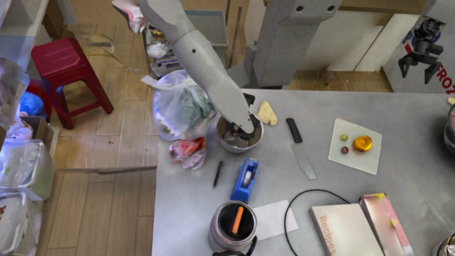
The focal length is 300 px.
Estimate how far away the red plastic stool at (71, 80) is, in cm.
178.1
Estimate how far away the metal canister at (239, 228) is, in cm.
87.5
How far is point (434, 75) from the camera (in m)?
2.075
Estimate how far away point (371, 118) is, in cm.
131.7
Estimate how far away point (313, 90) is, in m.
2.450
